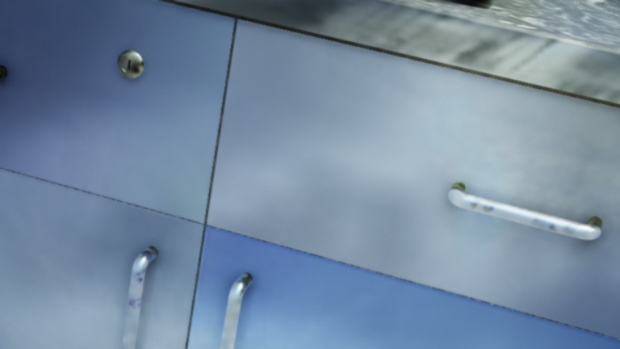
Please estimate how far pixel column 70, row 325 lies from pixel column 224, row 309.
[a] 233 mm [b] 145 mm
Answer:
b
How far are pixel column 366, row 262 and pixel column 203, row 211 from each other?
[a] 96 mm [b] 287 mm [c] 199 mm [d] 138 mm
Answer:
d
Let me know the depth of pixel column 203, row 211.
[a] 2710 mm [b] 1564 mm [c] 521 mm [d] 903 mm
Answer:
d
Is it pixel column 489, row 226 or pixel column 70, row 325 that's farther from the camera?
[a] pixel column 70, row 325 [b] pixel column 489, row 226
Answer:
a
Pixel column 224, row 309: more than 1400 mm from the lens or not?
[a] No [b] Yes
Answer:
a
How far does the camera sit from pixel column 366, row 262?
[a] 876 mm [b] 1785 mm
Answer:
a
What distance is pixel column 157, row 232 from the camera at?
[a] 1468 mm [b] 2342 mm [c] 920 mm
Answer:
c
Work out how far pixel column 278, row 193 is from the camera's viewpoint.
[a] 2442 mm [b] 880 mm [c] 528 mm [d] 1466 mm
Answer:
b
